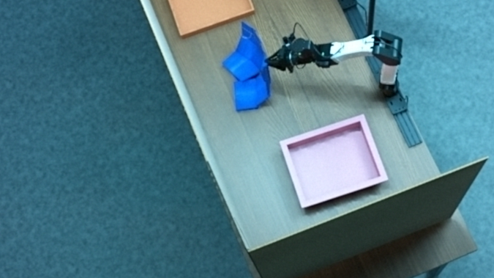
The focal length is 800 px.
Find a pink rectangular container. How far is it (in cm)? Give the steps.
Pixel: (358, 163)
Edges: (291, 175), (376, 146)
Apparent size = sqrt((376 - 291)^2 + (175 - 146)^2) = 90 px
Physical size: about 35.0 cm
Distance from the camera = focal length * physical size / apparent size = 800 * 35.0 / 90 = 311.1 cm
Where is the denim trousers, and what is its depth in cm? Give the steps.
Pixel: (248, 57)
Edges: (229, 71), (264, 61)
Apparent size = sqrt((264 - 229)^2 + (71 - 61)^2) = 36 px
Physical size: about 15.9 cm
Distance from the camera = focal length * physical size / apparent size = 800 * 15.9 / 36 = 353.3 cm
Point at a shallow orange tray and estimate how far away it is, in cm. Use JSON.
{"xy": [209, 4], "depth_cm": 344.4}
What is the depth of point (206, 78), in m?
3.357
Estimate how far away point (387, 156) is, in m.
3.199
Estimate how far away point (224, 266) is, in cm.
389.1
